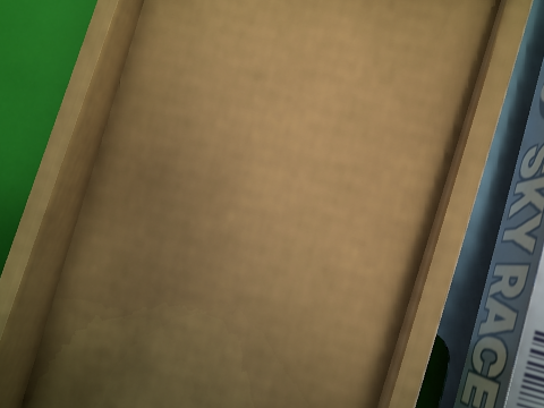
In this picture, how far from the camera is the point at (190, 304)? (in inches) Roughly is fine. 6
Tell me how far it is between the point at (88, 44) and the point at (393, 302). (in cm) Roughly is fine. 8
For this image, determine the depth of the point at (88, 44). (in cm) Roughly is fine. 14
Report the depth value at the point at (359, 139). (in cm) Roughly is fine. 15
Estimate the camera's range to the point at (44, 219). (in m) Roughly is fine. 0.14
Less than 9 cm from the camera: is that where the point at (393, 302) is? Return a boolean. false
